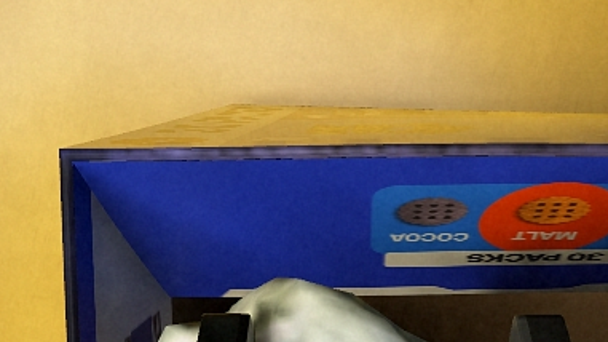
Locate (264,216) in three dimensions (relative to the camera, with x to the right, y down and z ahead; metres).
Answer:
(-0.011, 0.013, 0.244)

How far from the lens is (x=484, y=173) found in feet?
0.730

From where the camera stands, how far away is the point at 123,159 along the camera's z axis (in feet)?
0.718

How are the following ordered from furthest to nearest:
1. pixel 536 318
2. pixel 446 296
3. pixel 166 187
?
pixel 446 296 > pixel 166 187 > pixel 536 318

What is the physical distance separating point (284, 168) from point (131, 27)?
252mm

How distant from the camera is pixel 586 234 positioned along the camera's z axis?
252 mm

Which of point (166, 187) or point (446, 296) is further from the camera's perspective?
point (446, 296)

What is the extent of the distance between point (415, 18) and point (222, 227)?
22.7 centimetres

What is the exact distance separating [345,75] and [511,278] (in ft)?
0.625

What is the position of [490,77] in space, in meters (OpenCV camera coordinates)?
(0.097, -0.049, 0.440)

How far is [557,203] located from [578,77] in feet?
0.728

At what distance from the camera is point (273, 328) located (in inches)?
4.92

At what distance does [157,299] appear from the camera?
284 mm

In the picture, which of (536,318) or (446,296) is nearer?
(536,318)

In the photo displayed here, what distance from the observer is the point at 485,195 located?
9.17 inches

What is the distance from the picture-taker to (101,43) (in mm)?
449

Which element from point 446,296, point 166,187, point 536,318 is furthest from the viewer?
point 446,296

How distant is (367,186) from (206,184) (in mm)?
43

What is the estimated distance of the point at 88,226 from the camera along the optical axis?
230 millimetres

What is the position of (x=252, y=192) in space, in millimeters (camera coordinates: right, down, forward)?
(-14, 6, 232)

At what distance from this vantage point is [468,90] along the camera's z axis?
0.442 m
